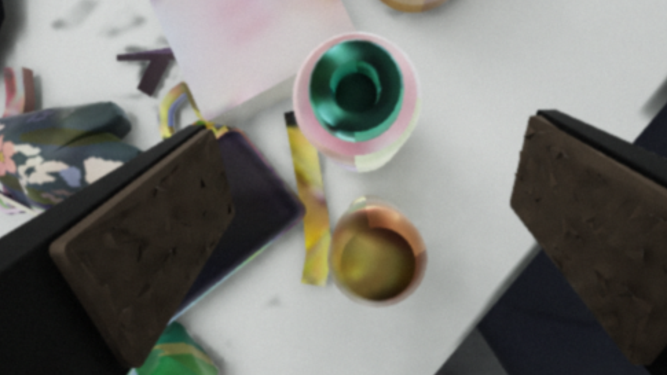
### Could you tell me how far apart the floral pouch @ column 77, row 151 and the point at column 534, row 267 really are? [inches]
26.6

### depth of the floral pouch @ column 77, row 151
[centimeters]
20.3

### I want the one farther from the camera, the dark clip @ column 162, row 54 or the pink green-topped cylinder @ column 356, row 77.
dark clip

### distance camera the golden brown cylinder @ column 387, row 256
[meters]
0.106

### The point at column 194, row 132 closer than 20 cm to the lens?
Yes.

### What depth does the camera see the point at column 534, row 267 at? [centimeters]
58.1

